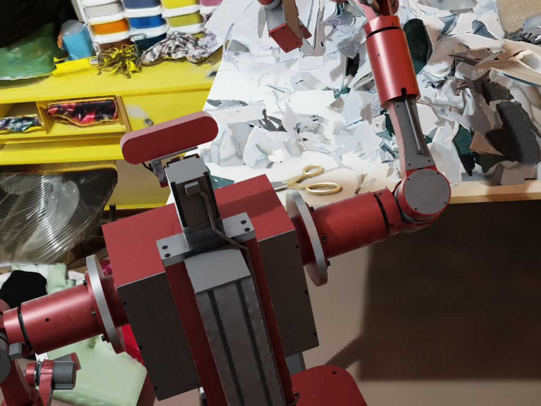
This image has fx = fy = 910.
**The spot at (151,224) is how far from the camera? No need to be exact. Tell me briefly.**
Maybe 5 feet.

**How far is the green bag @ (43,55) from me, looking through this camera? No need to be exact. Tell me briefly.**
Estimated at 9 feet.

**what depth is the patterned cloth @ (207,44) at
No need to be exact. Tell me briefly.**
Close to 9 feet.

**Quick one: depth of the orange tub @ (122,24)? No need to be exact. Tell me briefly.**
Roughly 9 feet from the viewpoint.

